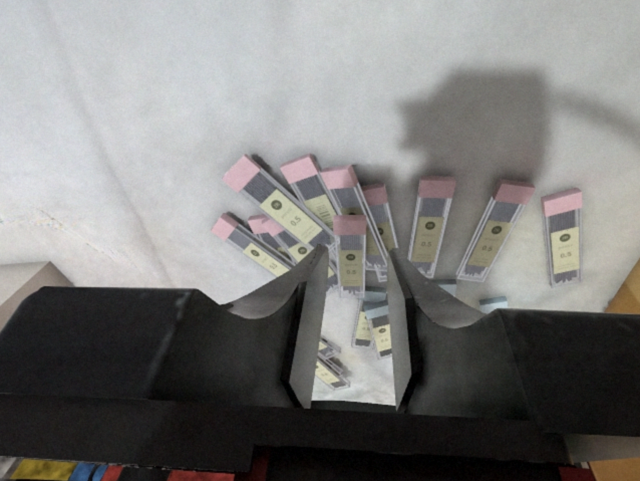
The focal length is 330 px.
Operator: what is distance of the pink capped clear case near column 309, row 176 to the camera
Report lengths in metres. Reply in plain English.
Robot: The estimated depth of the pink capped clear case near column 309, row 176 from the camera is 0.174 m.
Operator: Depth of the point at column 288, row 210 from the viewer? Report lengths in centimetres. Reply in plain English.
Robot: The range from the camera to the point at column 288, row 210 is 18.3 cm.
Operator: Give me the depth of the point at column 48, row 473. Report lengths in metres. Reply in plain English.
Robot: The point at column 48, row 473 lies at roughly 1.024 m from the camera.
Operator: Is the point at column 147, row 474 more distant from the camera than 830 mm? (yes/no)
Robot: no
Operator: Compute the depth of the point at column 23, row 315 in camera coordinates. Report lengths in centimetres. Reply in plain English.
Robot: The estimated depth of the point at column 23, row 315 from the camera is 4.0 cm.
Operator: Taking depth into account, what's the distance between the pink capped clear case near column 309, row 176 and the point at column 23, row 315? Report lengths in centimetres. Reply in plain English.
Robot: distance from the pink capped clear case near column 309, row 176 to the point at column 23, row 315 is roughly 14.4 cm
